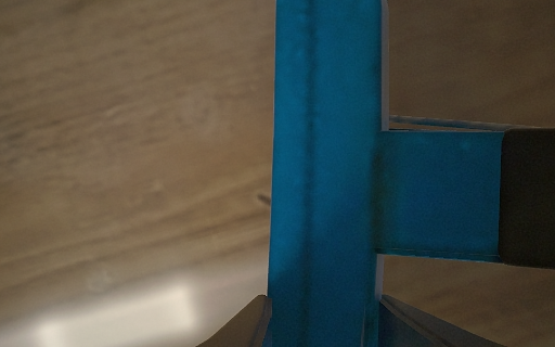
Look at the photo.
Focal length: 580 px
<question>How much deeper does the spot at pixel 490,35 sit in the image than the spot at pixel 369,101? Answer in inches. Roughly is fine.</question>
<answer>~3 inches</answer>
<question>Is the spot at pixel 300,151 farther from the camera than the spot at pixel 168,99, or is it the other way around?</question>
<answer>the spot at pixel 168,99</answer>
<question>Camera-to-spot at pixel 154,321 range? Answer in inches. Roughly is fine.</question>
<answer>~6 inches</answer>
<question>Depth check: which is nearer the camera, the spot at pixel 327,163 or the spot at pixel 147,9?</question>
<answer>the spot at pixel 327,163</answer>
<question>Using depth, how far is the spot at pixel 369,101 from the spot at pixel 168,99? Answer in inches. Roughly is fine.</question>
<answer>~3 inches</answer>
